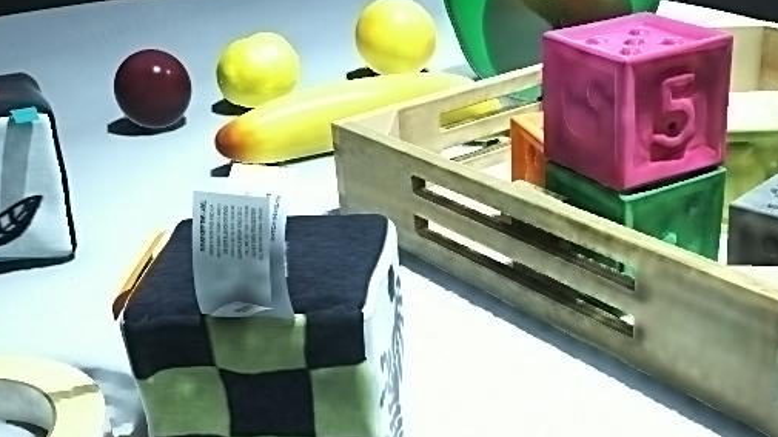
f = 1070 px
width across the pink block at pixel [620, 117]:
7cm
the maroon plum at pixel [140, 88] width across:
5cm
